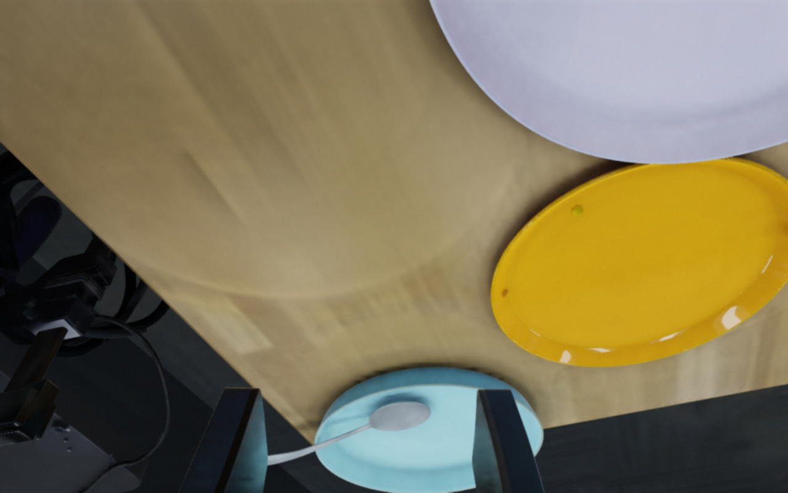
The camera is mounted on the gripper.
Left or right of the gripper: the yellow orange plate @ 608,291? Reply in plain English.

In this image, the yellow orange plate @ 608,291 sits on the gripper's right.

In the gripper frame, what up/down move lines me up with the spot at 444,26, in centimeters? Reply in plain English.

The gripper's vertical error to the spot at 444,26, expressed in its own frame, is 7.1 centimeters up.

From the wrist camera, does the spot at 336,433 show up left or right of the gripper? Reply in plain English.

Aligning the TCP with the spot at 336,433 requires a shift to the left.

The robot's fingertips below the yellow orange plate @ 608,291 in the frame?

Yes.

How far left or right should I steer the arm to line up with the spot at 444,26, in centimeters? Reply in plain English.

The left-right offset of the spot at 444,26 with respect to the end effector is 2.5 centimeters to the right.

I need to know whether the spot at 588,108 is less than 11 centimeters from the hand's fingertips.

no

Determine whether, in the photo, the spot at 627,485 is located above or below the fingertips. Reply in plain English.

In the photo, the spot at 627,485 is below the fingertips.

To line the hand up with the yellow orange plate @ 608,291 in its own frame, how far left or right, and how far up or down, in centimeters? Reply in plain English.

Aligning the claw with the yellow orange plate @ 608,291 in gripper coordinates takes 14.0 centimeters to the right and 8.6 centimeters down.

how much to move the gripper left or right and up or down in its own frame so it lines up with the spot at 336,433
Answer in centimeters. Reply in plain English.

The in-plane displacement from the gripper axis to the spot at 336,433 amounts to 4.4 centimeters to the left and 25.7 centimeters down.

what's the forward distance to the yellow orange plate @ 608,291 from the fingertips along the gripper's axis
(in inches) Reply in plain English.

Projected onto the approach axis, the distance from the fingertips to the yellow orange plate @ 608,291 comes to 8.0 inches.

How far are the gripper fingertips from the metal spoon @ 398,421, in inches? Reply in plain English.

The distance separating the metal spoon @ 398,421 from the fingertips is 13.3 inches.

